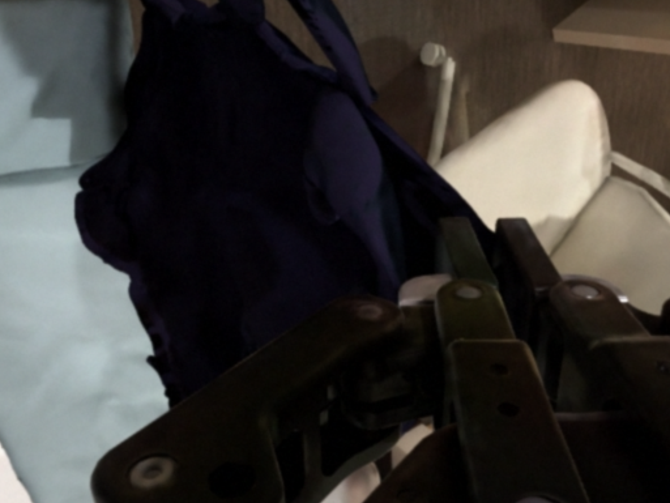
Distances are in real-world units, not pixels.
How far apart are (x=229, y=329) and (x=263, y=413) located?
230 mm

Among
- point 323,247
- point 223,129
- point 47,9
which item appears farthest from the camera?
point 47,9

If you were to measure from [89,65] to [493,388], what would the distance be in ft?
1.864

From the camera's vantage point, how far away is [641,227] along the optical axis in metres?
1.613

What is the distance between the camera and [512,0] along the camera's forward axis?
6.486ft

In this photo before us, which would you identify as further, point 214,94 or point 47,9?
point 47,9

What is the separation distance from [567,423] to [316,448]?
0.038 metres

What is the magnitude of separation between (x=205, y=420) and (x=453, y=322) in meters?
0.044

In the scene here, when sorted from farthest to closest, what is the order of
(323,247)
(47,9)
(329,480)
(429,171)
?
(47,9) → (323,247) → (429,171) → (329,480)

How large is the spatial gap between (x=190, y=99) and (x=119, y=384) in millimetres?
390

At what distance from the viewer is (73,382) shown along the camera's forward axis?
666 millimetres

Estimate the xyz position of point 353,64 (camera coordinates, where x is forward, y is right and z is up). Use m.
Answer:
(0.147, 0.004, 0.039)

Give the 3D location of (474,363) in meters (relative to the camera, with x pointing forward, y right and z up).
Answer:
(0.096, 0.020, -0.016)

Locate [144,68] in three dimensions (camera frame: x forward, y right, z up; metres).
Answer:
(0.586, -0.158, 0.152)

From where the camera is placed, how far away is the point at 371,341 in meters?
0.112

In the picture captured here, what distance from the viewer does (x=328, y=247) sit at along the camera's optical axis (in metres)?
0.266

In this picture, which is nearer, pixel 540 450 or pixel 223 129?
pixel 540 450

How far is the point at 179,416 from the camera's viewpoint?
9.4 centimetres

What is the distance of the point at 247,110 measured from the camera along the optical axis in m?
0.312

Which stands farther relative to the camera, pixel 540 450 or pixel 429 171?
pixel 429 171

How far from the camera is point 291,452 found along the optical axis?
108mm

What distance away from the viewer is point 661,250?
5.106ft

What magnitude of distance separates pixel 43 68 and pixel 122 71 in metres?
0.075
